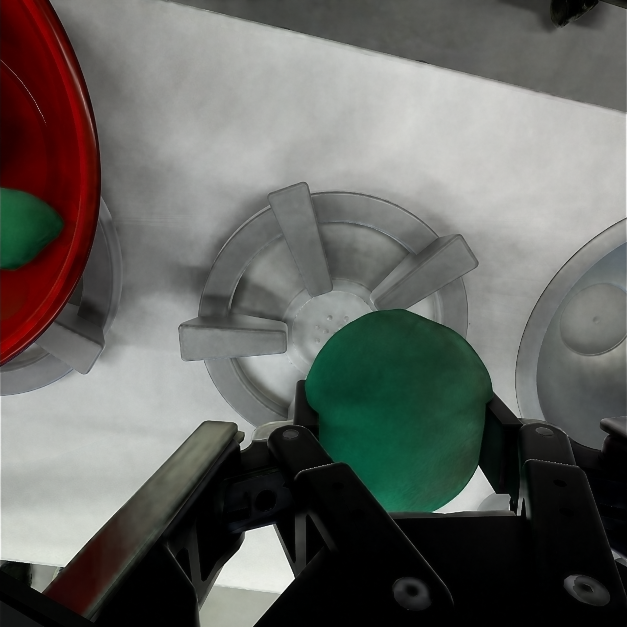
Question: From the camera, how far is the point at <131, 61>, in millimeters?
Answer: 199

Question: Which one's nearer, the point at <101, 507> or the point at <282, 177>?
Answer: point at <282, 177>

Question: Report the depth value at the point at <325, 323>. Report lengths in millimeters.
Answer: 223

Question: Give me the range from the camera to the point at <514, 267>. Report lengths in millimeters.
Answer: 233

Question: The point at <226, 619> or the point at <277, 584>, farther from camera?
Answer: point at <226, 619>

